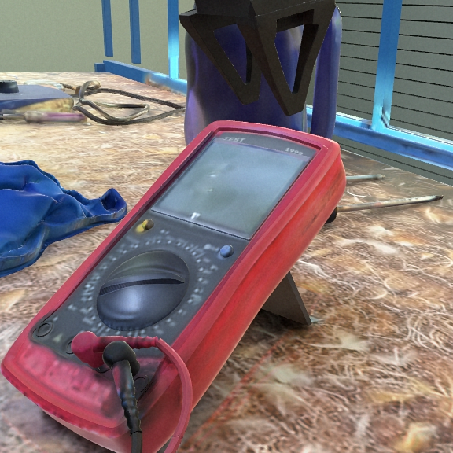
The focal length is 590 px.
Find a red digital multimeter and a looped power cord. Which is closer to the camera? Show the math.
Red digital multimeter: at (84, 354), depth ≈ 21.9 cm
Looped power cord: at (92, 90), depth ≈ 102.4 cm
Compare the depths: 21.9 < 102.4
Answer: red digital multimeter
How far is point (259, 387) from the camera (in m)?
0.285
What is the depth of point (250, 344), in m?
0.321
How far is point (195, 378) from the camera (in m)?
0.233
